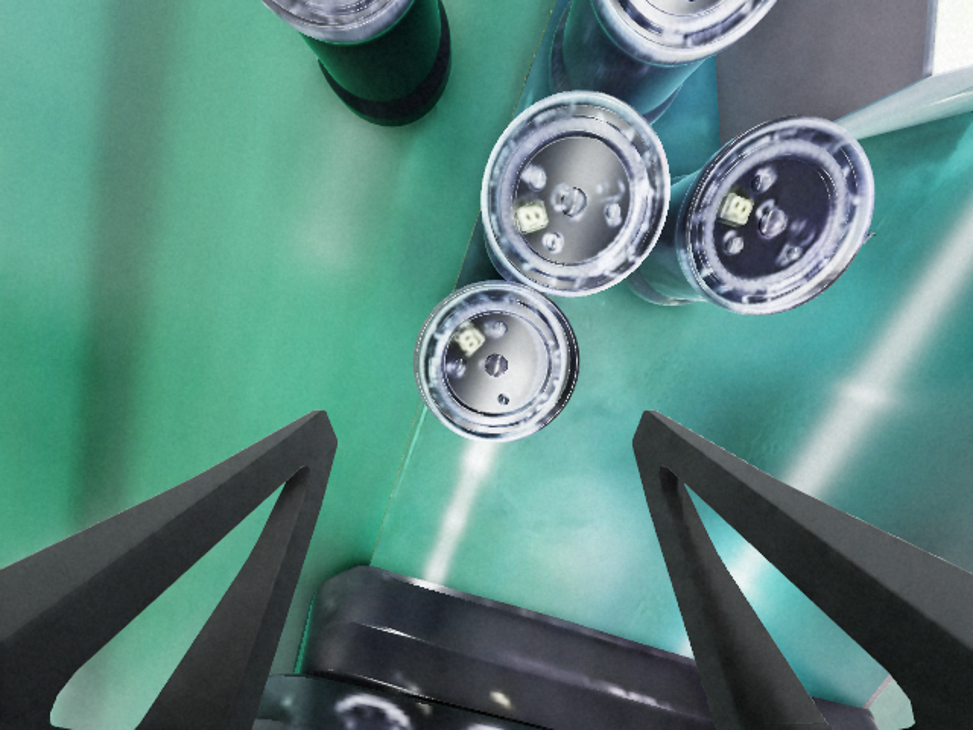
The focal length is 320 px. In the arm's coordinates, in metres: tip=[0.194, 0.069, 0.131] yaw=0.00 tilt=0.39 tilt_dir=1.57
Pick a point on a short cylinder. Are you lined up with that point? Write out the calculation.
Short cylinder: pixel (503, 371)
Spot straight below the gripper: (485, 377)
Offset right in the picture ~ 0.008 m
Offset up in the picture ~ 0.003 m
Picture right, in the arm's axes = (cos(yaw), sin(yaw)) = (cos(0.00), sin(0.00)) = (1.000, 0.000)
Picture up, in the arm's axes = (-sin(yaw), cos(yaw)) = (0.000, 1.000)
Move = offset right * picture right + offset up * picture up = 0.008 * (1.000, 0.000) + 0.003 * (0.000, 1.000) = (0.008, 0.003) m
New position = tip + move = (0.194, 0.069) + (0.008, 0.003) = (0.202, 0.072) m
Length of the move = sqrt(0.008**2 + 0.003**2) = 0.009 m
Lined up (within 0.02 m)? 0.009 < 0.02, so yes
